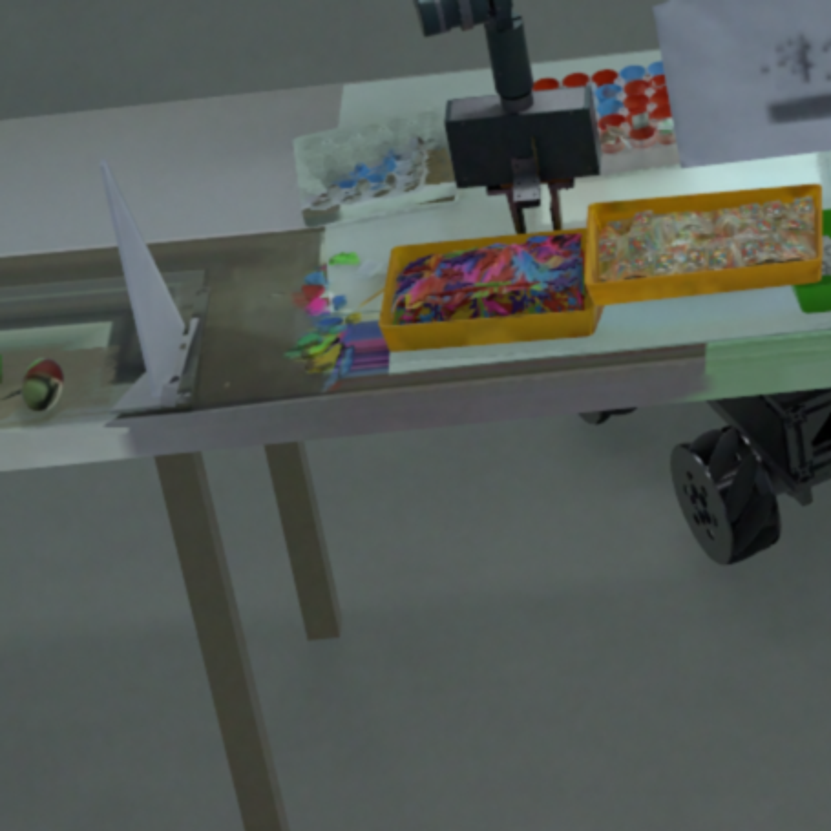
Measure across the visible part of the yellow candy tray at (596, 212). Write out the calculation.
Actual span ≈ 24.2 cm
Opposite edges: (586, 255), (821, 234)
Span in the image = √((821 - 586)² + (255 - 234)²) = 236 px
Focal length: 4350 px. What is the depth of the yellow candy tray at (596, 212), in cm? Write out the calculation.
Depth = focal length × actual span / span in the image = 4350 × 24.2 / 236 = 446.1 cm
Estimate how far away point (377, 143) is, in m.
4.775
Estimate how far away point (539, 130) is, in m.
4.469
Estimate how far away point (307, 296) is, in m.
4.563
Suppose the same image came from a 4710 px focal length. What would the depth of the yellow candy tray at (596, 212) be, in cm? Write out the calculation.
Depth = focal length × actual span / span in the image = 4710 × 24.2 / 236 = 483.0 cm
